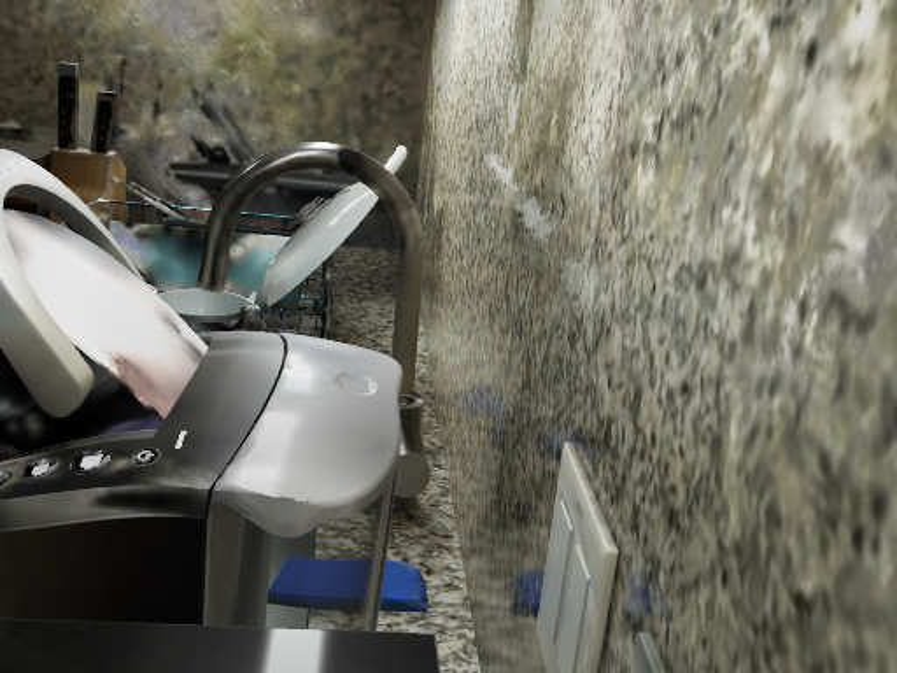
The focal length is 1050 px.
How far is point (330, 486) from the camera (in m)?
0.407
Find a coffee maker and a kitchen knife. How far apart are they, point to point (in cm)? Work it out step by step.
Coffee maker: pixel (281, 559), depth: about 40.2 cm
Kitchen knife: pixel (70, 118), depth: about 174.7 cm
Gap across the image: about 71.9 cm
Depth gap = 174.7 - 40.2 = 134.5 cm
Straight-line distance = sqrt(gap across the image^2 + depth gap^2) = sqrt(71.9^2 + 134.5^2) = 152.5 cm
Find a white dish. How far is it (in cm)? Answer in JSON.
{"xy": [339, 225], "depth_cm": 134.3}
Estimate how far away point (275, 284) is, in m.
1.368
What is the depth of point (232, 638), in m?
0.320
